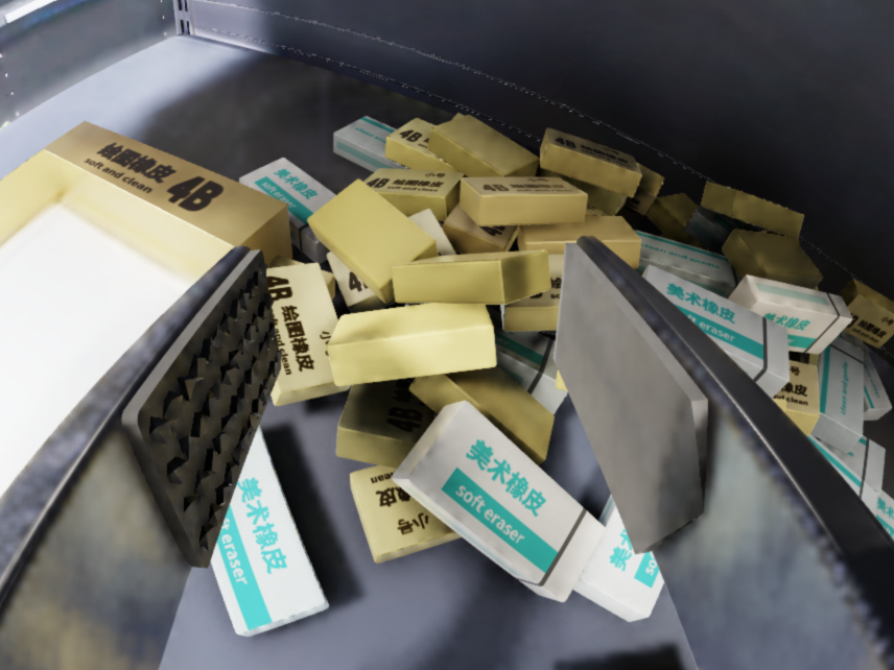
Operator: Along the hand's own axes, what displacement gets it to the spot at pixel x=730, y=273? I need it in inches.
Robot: right 4.3 inches, then down 0.6 inches, then forward 2.3 inches
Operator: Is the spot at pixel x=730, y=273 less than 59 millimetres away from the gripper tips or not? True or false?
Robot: false
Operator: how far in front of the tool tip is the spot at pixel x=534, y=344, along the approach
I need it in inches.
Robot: 1.6 inches
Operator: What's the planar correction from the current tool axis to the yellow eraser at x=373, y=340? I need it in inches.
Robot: left 0.4 inches, then down 0.5 inches
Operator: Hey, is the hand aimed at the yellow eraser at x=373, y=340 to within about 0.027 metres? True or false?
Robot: true
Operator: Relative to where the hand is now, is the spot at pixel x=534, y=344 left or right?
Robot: right
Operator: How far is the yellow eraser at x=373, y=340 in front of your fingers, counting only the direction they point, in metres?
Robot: 0.012 metres
